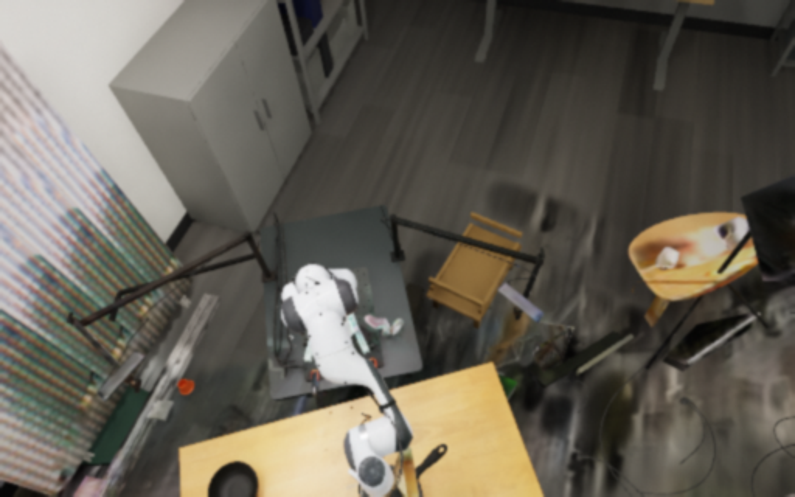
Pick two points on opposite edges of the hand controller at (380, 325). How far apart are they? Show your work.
Real size ≈ 13.2 cm
Edge pixels: (368, 324), (400, 327)
Apparent size = √((400 − 368)² + (327 − 324)²) = 32 px
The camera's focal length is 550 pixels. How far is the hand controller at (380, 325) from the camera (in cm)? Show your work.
Distance from the camera = focal length × real size ÷ apparent size = 550 × 13.2 ÷ 32 = 226.9 cm
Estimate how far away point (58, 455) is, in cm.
248.0
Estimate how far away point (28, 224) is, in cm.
212.2
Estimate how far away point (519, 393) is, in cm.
277.7
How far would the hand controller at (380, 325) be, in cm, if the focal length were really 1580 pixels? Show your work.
Distance from the camera = focal length × real size ÷ apparent size = 1580 × 13.2 ÷ 32 = 651.8 cm
